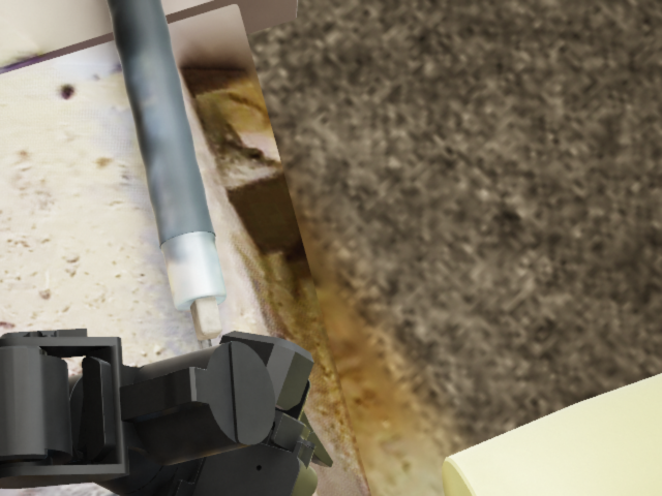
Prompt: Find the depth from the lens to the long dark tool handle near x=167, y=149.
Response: 1.84 meters

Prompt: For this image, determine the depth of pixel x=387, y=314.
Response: 2.22 meters

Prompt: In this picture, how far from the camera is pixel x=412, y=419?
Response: 2.20 meters

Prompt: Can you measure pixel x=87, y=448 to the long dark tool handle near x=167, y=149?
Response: 0.49 meters

